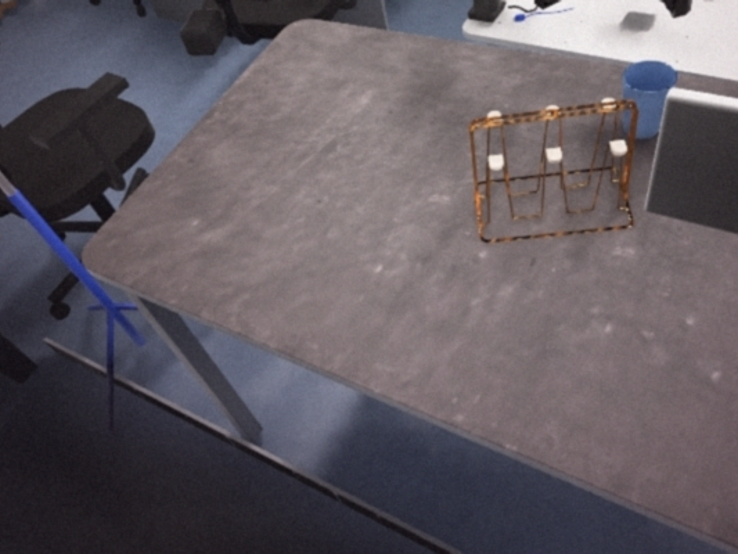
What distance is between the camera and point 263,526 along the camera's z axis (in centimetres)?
161.8

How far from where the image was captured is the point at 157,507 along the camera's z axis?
5.592 ft

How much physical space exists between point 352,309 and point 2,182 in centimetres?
94.8

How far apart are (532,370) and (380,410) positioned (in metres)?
0.913

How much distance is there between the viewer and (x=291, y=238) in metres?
1.122

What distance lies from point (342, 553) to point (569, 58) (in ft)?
3.911

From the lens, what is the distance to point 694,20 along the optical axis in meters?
1.286

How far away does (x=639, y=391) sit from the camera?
83.7 cm

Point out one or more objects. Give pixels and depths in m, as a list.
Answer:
- gold cup rack [550,155]: 0.917 m

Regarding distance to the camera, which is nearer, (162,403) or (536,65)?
(536,65)

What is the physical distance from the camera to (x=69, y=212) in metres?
1.803

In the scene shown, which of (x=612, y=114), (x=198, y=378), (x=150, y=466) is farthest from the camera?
(x=150, y=466)

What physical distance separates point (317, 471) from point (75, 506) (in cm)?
65.0

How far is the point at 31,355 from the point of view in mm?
2103

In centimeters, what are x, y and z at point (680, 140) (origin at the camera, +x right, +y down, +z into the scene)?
(16.7, -7.3, 34.9)

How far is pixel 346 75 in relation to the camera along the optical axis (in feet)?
4.533

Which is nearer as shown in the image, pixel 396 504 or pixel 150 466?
pixel 396 504

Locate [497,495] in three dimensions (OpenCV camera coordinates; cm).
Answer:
(30.5, 51.6, 155.1)
